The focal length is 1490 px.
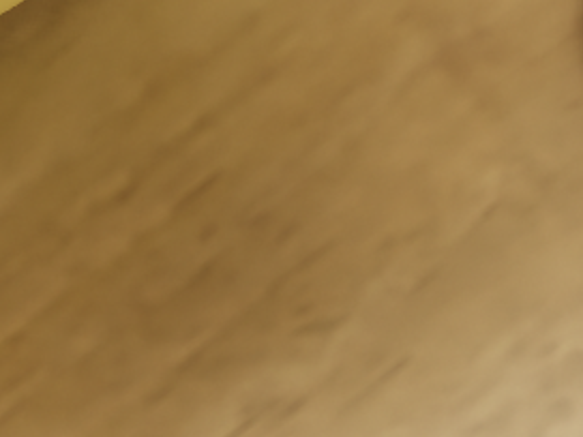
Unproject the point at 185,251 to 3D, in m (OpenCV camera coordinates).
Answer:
(-0.014, 0.004, 0.193)

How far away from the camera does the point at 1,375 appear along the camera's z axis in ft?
0.633

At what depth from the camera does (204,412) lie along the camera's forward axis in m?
0.194

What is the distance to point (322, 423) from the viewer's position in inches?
7.66

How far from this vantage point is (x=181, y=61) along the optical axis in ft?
0.633

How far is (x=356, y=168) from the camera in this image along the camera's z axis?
0.194 meters

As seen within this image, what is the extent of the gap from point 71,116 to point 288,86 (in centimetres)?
2.8

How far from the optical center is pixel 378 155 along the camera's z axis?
0.637 ft

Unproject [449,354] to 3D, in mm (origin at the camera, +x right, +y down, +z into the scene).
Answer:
(21, 18, 195)

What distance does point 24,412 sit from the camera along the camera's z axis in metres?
0.193

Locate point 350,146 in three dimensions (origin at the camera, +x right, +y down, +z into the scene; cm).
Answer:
(0.8, -0.9, 19.4)

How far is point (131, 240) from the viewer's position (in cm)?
19.3

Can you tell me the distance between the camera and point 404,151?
7.64 inches
